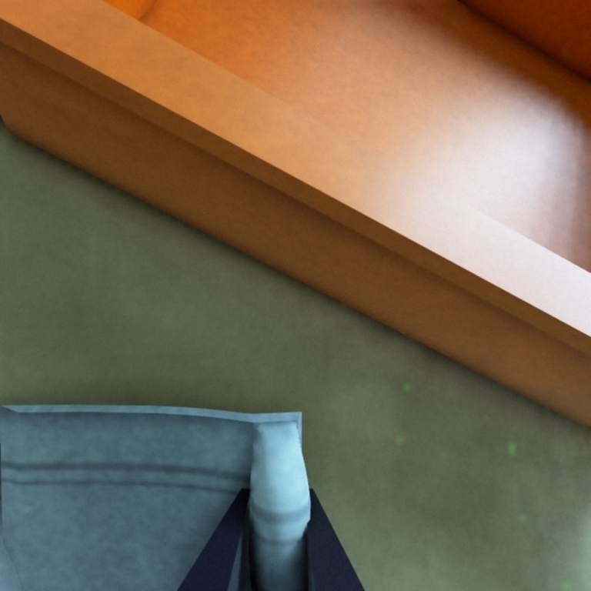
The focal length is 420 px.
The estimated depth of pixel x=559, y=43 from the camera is 0.30m.
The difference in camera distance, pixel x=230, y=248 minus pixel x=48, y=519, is 0.08m.
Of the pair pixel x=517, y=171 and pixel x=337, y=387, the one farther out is pixel x=517, y=171.
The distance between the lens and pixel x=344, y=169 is 0.12m.
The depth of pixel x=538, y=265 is 0.12m.
